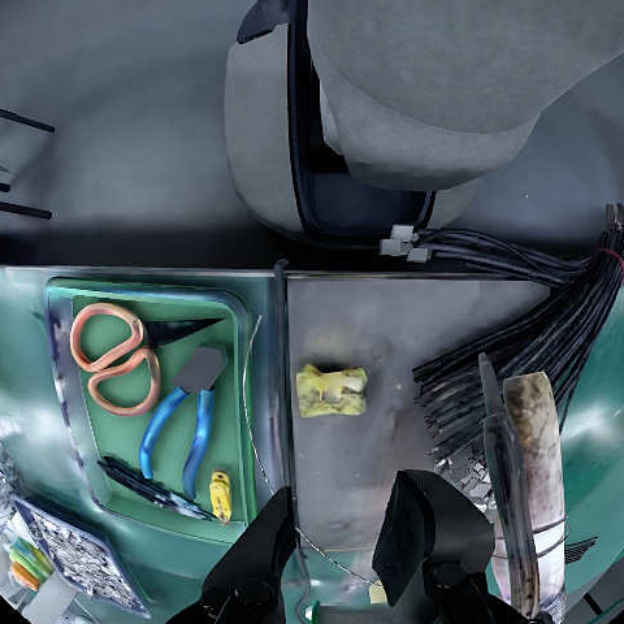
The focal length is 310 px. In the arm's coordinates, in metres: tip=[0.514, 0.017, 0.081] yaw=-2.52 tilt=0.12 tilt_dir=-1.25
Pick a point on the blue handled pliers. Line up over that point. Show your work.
Blue handled pliers: at (208, 355)
Going straight down, the gripper lands at: (324, 395)
Error right in the picture ≈ -0.071 m
Error up in the picture ≈ 0.024 m
Picture right, in the arm's axes = (cos(yaw), sin(yaw)) = (cos(-2.52), sin(-2.52)) = (-0.813, -0.582)
Picture up, in the arm's axes = (-sin(yaw), cos(yaw)) = (0.582, -0.813)
Move = error right * picture right + error up * picture up = -0.071 * (-0.813, -0.582) + 0.024 * (0.582, -0.813) = (0.072, 0.022) m
New position = tip + move = (0.514, 0.017) + (0.072, 0.022) = (0.586, 0.039) m
Length of the move = sqrt(0.072^2 + 0.022^2) = 0.075 m
Lined up before moving (within 0.02 m)? 0.075 >= 0.02, so no
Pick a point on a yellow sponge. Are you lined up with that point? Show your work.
Yellow sponge: at (313, 389)
Going straight down, the gripper lands at: (324, 395)
Error right in the picture ≈ -0.007 m
Error up in the picture ≈ 0.005 m
Picture right, in the arm's axes = (cos(yaw), sin(yaw)) = (cos(-2.52), sin(-2.52)) = (-0.813, -0.582)
Picture up, in the arm's axes = (-sin(yaw), cos(yaw)) = (0.582, -0.813)
Move = error right * picture right + error up * picture up = -0.007 * (-0.813, -0.582) + 0.005 * (0.582, -0.813) = (0.009, 0.000) m
New position = tip + move = (0.514, 0.017) + (0.009, 0.000) = (0.523, 0.017) m
Length of the move = sqrt(0.009^2 + 0.000^2) = 0.009 m
Lined up (within 0.02 m)? 0.009 < 0.02, so yes
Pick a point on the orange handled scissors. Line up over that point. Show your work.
Orange handled scissors: at (183, 329)
Going straight down, the gripper lands at: (324, 395)
Error right in the picture ≈ -0.089 m
Error up in the picture ≈ 0.038 m
Picture right, in the arm's axes = (cos(yaw), sin(yaw)) = (cos(-2.52), sin(-2.52)) = (-0.813, -0.582)
Picture up, in the arm's axes = (-sin(yaw), cos(yaw)) = (0.582, -0.813)
Move = error right * picture right + error up * picture up = -0.089 * (-0.813, -0.582) + 0.038 * (0.582, -0.813) = (0.094, 0.021) m
New position = tip + move = (0.514, 0.017) + (0.094, 0.021) = (0.608, 0.038) m
Length of the move = sqrt(0.094^2 + 0.021^2) = 0.096 m
Lined up before moving (within 0.02 m)? 0.096 >= 0.02, so no
